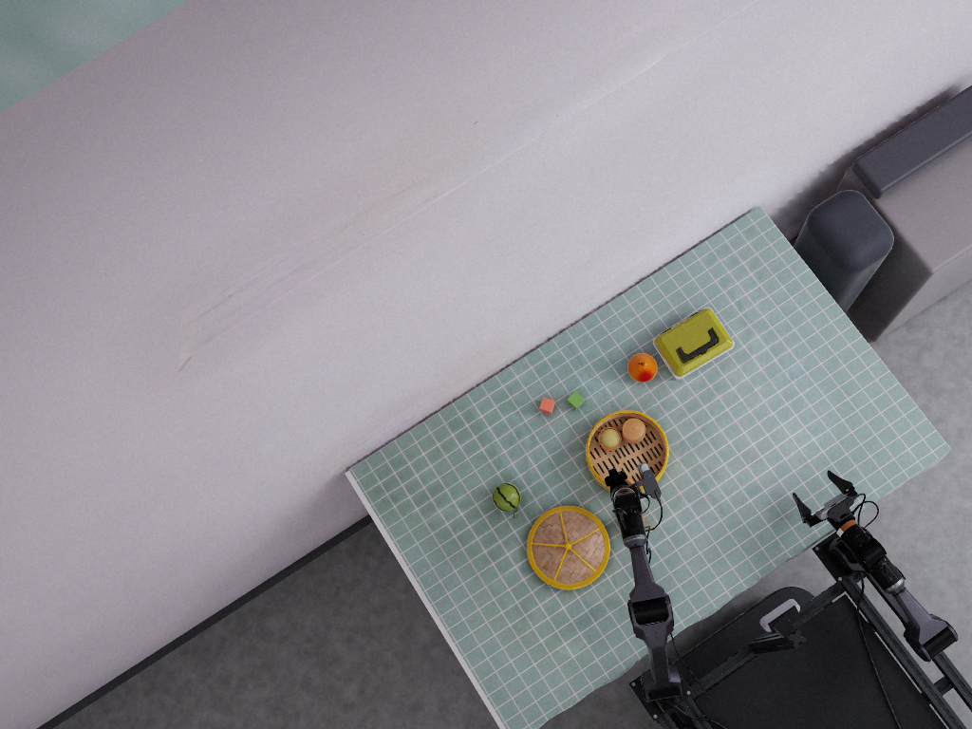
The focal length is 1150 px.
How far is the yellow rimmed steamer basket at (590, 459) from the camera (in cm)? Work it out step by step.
Physical size: about 21.8 cm
Edges: (585, 456), (667, 440)
Size in pixels = sqrt((667 - 585)^2 + (456 - 440)^2) = 84 px
Depth = focal length * physical size / size in pixels = 1150 * 21.8 / 84 = 298.5 cm
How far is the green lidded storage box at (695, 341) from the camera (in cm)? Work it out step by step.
Physical size: about 18.6 cm
Edges: (663, 360), (723, 325)
Size in pixels = sqrt((723 - 663)^2 + (360 - 325)^2) = 69 px
Depth = focal length * physical size / size in pixels = 1150 * 18.6 / 69 = 310.0 cm
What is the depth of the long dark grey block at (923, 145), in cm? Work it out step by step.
Physical size: about 13.1 cm
Edges: (909, 124), (934, 163)
Size in pixels = sqrt((934 - 909)^2 + (163 - 124)^2) = 46 px
Depth = focal length * physical size / size in pixels = 1150 * 13.1 / 46 = 327.5 cm
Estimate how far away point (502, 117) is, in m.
1.893
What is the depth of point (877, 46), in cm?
267.3
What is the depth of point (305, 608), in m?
3.794
